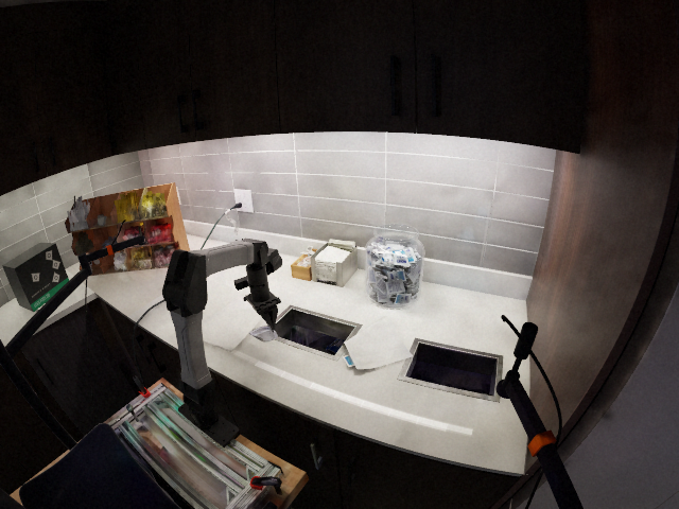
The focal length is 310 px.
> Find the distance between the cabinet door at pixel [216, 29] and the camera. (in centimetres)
82.5cm
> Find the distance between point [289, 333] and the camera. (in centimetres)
123.2cm
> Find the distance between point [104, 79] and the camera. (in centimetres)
119.9cm
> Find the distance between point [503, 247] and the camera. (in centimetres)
104.6cm
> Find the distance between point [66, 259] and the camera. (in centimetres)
146.2cm
